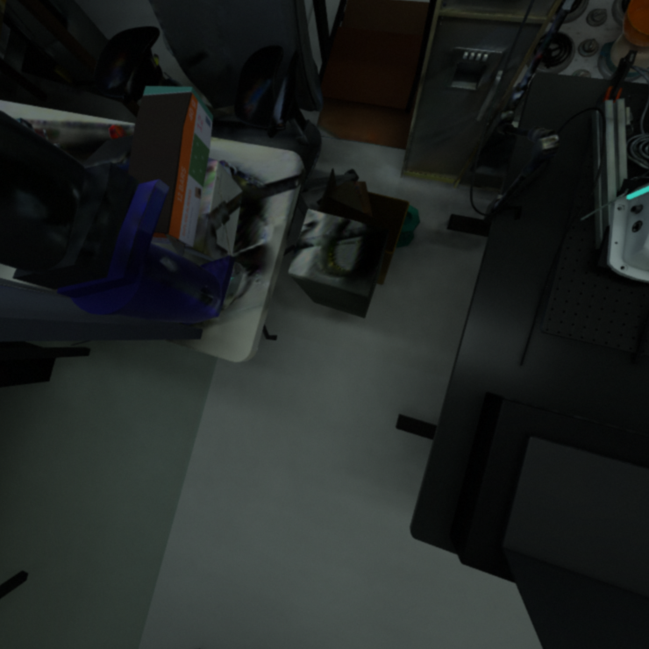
**Question:** how far away is the carton at [219, 209] from the camera in this shot
1. 14.6 centimeters
2. 41.5 centimeters
3. 24.6 centimeters
4. 69.9 centimeters
**Answer:** 4

**Question:** how far away is point [319, 478] from the camera in this shot
1. 143.8 centimeters
2. 98.0 centimeters
**Answer:** 1

**Question:** how far away is point [411, 332] from the camera in this shot
1. 298.5 centimeters
2. 142.1 centimeters
**Answer:** 2

**Question:** how far away is point [451, 308] from the camera in this shot
1. 140.1 centimeters
2. 55.2 centimeters
3. 87.9 centimeters
**Answer:** 1

**Question:** how far away is point [489, 50] from the camera in this shot
1. 54.0 centimeters
2. 80.5 centimeters
**Answer:** 2

**Question:** how far away is point [460, 24] from the camera in this shot
1. 76.5 centimeters
2. 53.1 centimeters
**Answer:** 1

**Question:** Work out whether point [507, 73] or point [380, 170] is the more distant one.
1. point [380, 170]
2. point [507, 73]
**Answer:** 1

